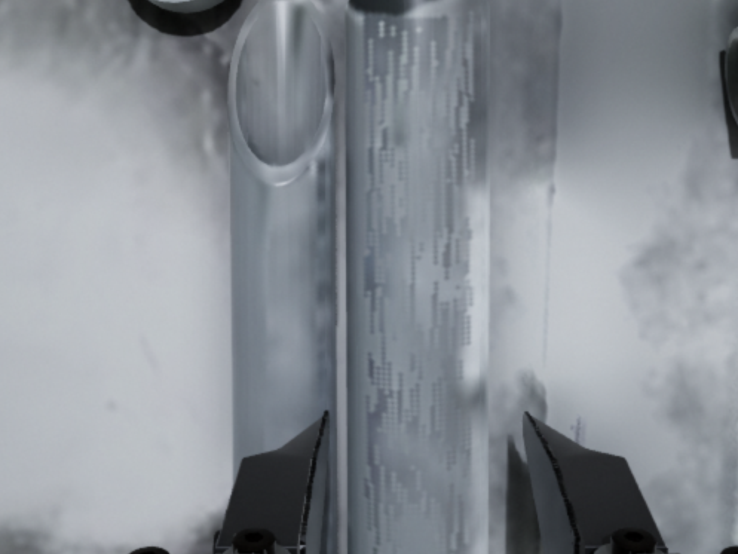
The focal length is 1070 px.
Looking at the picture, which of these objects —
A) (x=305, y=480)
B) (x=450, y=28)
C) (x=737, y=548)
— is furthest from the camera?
(x=450, y=28)

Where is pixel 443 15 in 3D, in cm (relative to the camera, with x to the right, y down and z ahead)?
(1.4, -4.8, 19.3)

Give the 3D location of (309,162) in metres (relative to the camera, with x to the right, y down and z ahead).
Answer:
(-0.011, -0.022, 0.204)

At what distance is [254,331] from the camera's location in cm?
20.6

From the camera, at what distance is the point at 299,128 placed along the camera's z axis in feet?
0.72

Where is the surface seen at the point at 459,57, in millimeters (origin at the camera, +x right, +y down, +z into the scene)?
(17, -40, 195)

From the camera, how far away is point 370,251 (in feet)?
0.66

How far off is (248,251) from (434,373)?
0.139ft

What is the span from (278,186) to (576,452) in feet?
0.25

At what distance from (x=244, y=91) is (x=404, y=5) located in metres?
0.04

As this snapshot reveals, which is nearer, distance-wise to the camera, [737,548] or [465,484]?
[737,548]

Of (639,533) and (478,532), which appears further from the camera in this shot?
(478,532)

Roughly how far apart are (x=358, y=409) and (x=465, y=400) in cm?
2.1

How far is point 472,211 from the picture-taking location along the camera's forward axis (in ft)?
0.66

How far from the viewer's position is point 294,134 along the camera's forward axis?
22.1 cm

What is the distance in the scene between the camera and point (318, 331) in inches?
8.19

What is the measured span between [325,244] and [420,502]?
0.05 meters

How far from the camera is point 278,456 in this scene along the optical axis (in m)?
0.17

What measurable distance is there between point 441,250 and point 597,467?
0.05m

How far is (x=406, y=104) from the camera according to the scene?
0.19 meters

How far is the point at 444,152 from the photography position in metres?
0.20

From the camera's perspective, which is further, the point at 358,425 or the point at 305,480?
the point at 358,425

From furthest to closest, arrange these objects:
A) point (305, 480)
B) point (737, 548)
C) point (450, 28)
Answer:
1. point (450, 28)
2. point (305, 480)
3. point (737, 548)
